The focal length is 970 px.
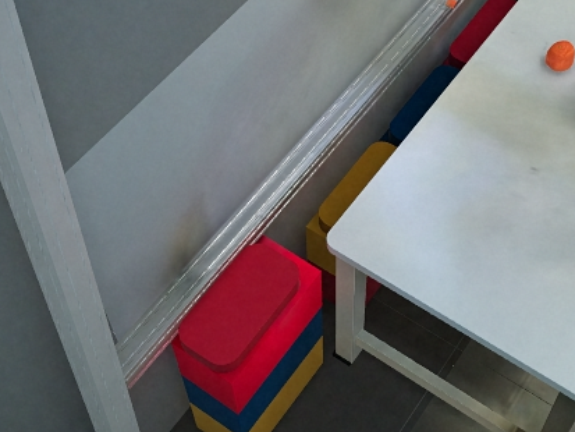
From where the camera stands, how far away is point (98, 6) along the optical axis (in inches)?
52.23

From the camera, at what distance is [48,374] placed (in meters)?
1.737

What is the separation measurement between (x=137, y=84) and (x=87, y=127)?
0.355 feet

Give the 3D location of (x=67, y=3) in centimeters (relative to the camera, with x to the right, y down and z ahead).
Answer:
(-28.5, -27.6, 127.2)

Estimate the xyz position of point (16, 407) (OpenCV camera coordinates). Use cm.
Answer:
(-45.5, 32.0, 170.4)

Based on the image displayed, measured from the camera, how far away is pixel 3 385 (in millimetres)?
1633

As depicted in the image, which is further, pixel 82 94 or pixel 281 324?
pixel 281 324

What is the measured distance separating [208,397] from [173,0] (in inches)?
37.30

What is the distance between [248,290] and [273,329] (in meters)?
0.093

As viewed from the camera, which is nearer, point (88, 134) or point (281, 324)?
point (88, 134)

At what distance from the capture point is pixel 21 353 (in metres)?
1.628

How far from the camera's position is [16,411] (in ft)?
5.615

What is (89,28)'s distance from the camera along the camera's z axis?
4.386ft

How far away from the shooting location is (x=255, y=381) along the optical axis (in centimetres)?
203.3

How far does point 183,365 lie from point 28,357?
446 mm

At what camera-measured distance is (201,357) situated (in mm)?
1916
